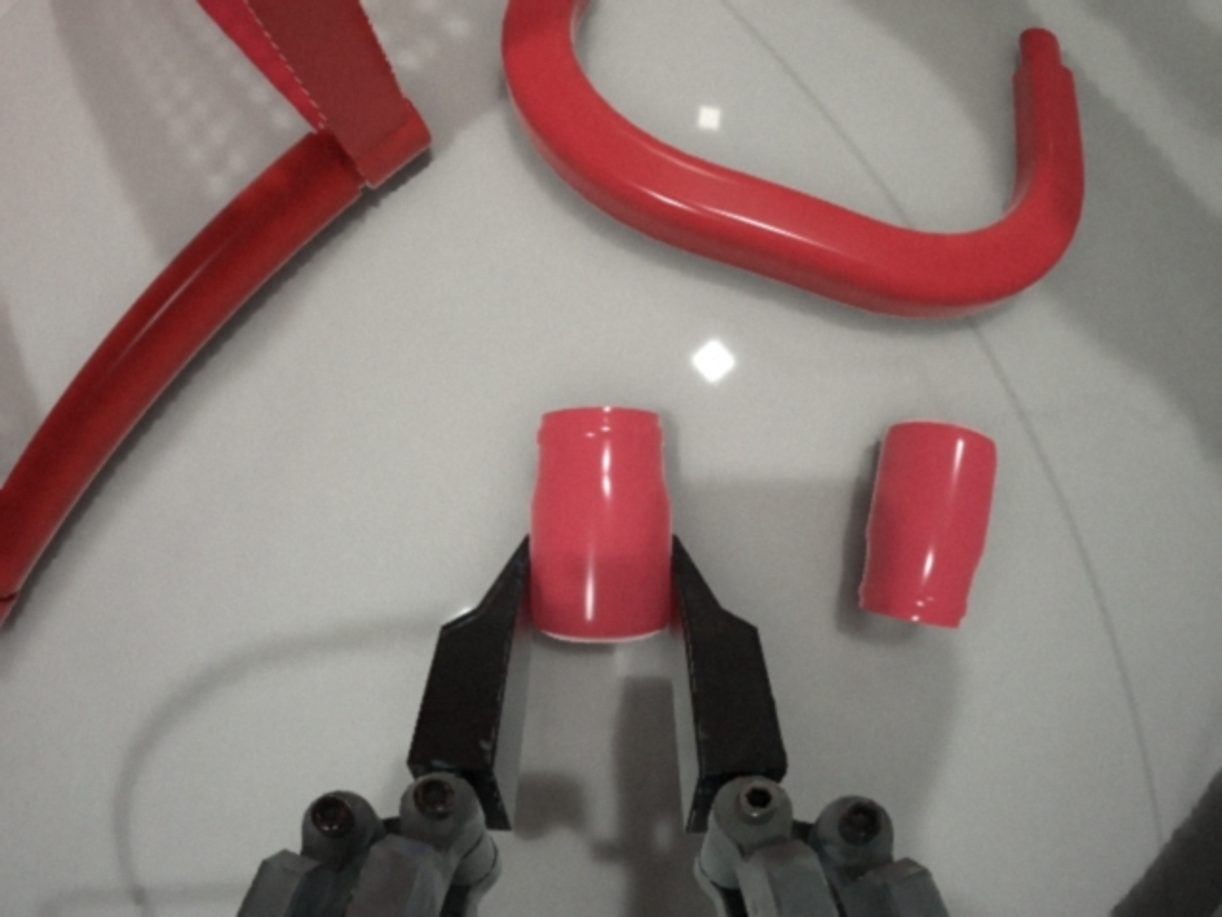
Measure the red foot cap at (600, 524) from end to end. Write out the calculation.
Physical size ≈ 4.1 cm
Edges: (600, 407), (600, 641)
Size in pixels = 641 - 407 = 234 px
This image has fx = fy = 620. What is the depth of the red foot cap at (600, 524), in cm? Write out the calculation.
Depth = focal length · physical size / size in pixels = 620 · 4.1 / 234 = 10.9 cm
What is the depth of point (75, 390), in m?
0.12
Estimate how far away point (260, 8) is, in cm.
7.4
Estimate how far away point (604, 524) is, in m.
0.10
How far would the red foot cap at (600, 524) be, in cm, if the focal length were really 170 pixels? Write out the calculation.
Depth = focal length · physical size / size in pixels = 170 · 4.1 / 234 = 3.0 cm
